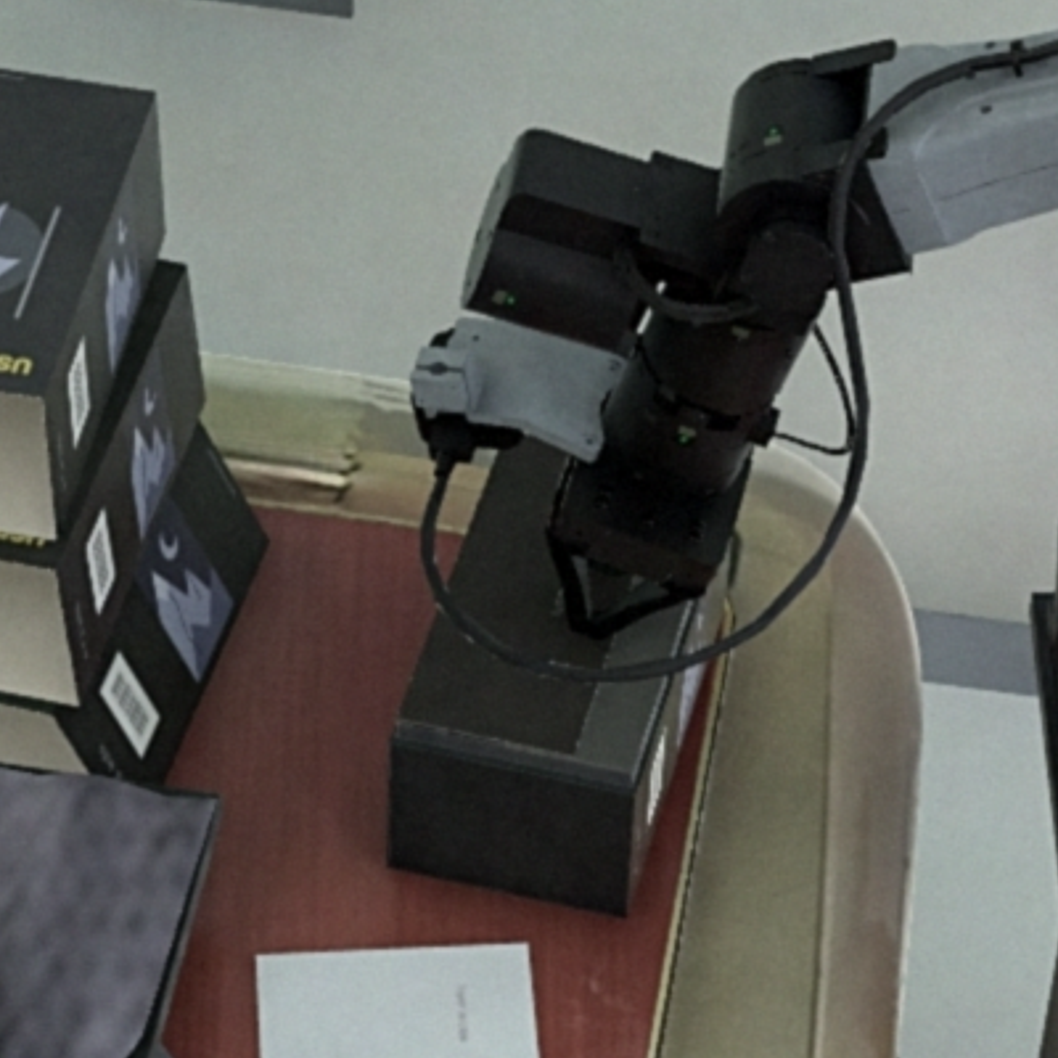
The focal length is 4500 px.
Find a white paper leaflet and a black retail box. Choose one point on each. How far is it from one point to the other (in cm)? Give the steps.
White paper leaflet: at (413, 1017), depth ≈ 177.3 cm
Black retail box: at (453, 842), depth ≈ 180.7 cm
Difference in the image plane ≈ 6.8 cm
Depth difference = 180.7 − 177.3 = 3.4 cm
Straight-line distance = √(difference in the image plane² + depth difference²) = √(6.8² + 3.4²) = 7.6 cm
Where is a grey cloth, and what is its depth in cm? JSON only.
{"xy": [22, 911], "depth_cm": 170.9}
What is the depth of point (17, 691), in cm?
178.3
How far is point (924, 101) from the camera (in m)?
1.587
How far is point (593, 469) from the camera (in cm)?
171.8
